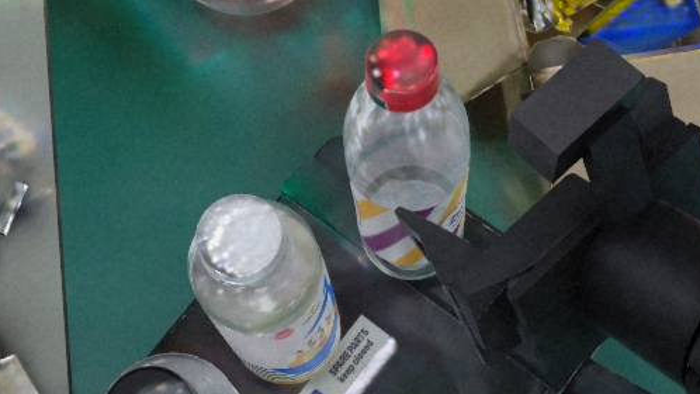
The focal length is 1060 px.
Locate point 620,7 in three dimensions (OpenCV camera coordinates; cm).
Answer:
(18.6, -13.0, 73.7)

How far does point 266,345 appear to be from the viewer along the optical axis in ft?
1.737

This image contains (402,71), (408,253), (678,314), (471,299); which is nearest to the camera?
(678,314)

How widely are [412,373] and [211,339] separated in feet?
0.404

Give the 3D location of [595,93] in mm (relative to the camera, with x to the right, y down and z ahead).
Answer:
(83, -35, 361)

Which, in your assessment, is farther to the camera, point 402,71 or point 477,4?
point 477,4

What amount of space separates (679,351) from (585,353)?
0.223ft

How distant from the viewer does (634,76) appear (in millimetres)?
362

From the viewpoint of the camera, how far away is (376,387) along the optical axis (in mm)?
622

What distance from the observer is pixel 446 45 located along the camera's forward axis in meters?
0.759

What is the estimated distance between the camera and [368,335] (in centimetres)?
63.3

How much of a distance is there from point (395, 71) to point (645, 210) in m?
0.116

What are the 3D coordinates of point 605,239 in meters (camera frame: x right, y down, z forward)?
(0.098, 0.016, 0.410)

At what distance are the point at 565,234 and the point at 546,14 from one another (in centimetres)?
38.8

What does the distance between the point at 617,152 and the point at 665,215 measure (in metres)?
0.054

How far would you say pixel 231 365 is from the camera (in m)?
0.633

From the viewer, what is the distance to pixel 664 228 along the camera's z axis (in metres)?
0.403

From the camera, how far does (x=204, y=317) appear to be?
0.645m

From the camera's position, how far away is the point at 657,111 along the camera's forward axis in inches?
17.65

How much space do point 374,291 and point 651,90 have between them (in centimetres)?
25.2

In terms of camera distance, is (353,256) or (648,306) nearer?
(648,306)

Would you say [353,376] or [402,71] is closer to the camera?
[402,71]

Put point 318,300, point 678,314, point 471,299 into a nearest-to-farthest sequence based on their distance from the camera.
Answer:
point 678,314 → point 471,299 → point 318,300
